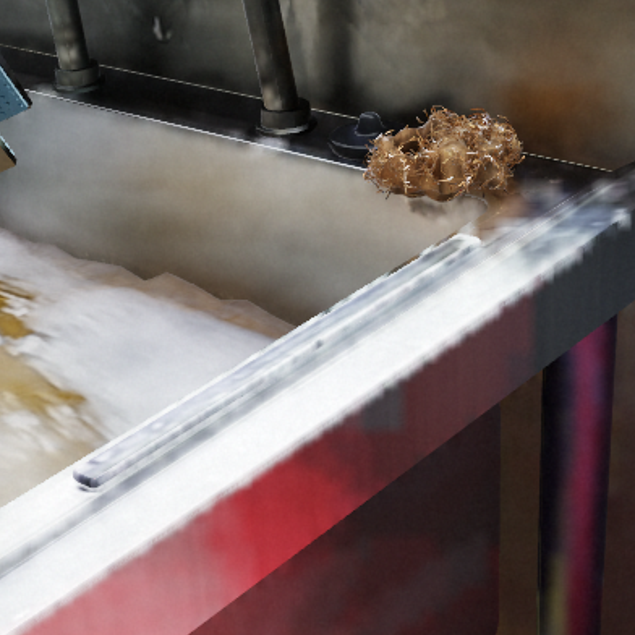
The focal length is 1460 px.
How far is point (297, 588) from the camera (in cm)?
70.0
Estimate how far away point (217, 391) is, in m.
0.595
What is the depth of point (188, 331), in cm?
87.6
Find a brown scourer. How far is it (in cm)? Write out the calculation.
Position in the image: (423, 166)
Opposite edges: (367, 149), (521, 158)
Apparent size = √((521 − 367)² + (158 − 149)²) = 154 px
Real size ≈ 8.0 cm
Depth = focal length × real size ÷ apparent size = 1460 × 8.0 ÷ 154 = 75.8 cm
